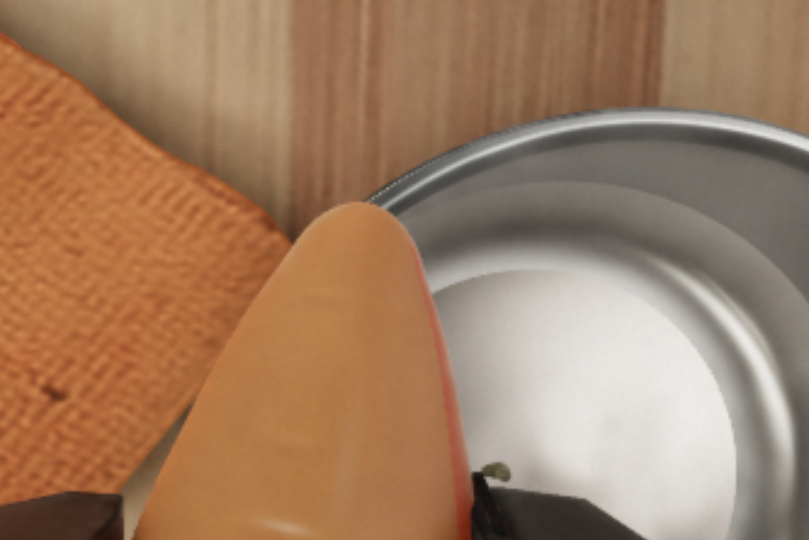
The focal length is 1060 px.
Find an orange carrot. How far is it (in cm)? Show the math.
Pixel: (326, 395)
Opposite edges: (148, 501), (473, 501)
Size in the image = 473 - 148 = 325 px
True size ≈ 2.7 cm
Distance from the camera = focal length * true size / size in the image = 1060 * 2.7 / 325 = 8.8 cm
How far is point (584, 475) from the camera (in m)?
0.180
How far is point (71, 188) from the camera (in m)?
0.157
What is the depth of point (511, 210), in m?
0.168
